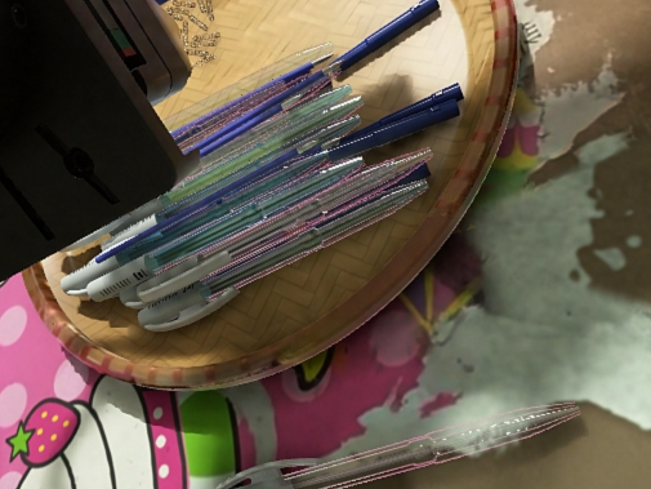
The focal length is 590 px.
lens-to-white capped clear pen barrel @ (x=344, y=474) distance (centimetres): 20.6
viewer distance to pixel (x=147, y=177) (centimetres): 11.4
pixel (x=649, y=306) z distance from camera (centimetres): 19.0
estimated depth of pixel (x=22, y=4) (centimetres): 10.4
pixel (x=335, y=449) z-depth (centimetres): 22.2
depth of pixel (x=433, y=299) (centimetres): 22.6
pixel (x=134, y=23) distance to camera (centimetres): 11.9
pixel (x=337, y=333) camera range (centimetres): 22.1
